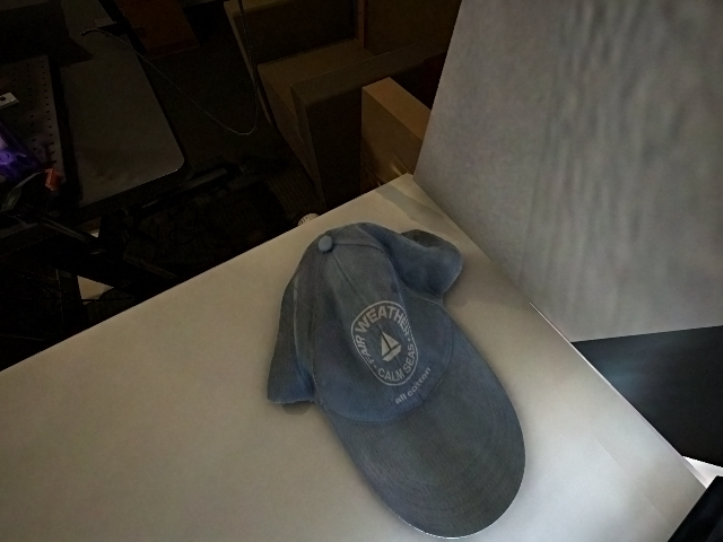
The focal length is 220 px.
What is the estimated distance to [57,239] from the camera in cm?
42.1

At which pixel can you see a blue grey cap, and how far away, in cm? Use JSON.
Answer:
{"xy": [442, 405], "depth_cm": 17.0}

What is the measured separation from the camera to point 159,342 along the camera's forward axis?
0.226 meters

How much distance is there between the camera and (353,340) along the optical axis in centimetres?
17.1

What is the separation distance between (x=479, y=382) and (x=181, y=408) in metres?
0.270

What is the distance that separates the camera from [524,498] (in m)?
0.179

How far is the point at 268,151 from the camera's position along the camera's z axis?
4.733 feet

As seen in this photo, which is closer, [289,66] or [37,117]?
[37,117]

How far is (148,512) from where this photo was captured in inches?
6.90

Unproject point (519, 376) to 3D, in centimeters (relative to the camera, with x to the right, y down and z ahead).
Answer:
(15.4, 10.3, 21.5)

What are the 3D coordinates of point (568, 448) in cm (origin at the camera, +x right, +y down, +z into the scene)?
(18.1, 15.5, 19.2)

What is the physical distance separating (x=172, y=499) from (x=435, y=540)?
8.33 inches

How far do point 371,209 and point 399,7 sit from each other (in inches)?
49.17

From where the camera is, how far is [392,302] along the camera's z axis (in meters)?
0.169

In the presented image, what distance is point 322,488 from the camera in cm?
18.1

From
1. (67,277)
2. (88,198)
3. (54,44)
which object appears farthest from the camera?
(67,277)

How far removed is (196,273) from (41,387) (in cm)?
103.8

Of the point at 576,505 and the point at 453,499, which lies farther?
the point at 576,505
